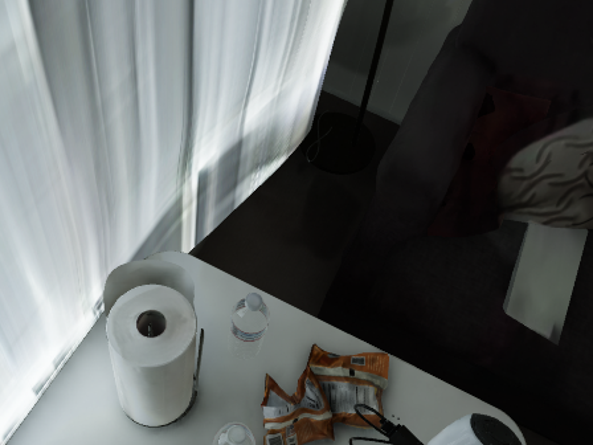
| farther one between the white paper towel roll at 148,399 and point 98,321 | point 98,321 |
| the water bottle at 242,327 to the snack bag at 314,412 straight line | 7.5 in |
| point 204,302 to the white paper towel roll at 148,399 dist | 11.5 in |
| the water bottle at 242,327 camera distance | 42.7 in |
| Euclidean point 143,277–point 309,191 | 55.2 in |
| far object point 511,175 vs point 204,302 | point 511,175 |
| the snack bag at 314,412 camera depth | 44.0 in |
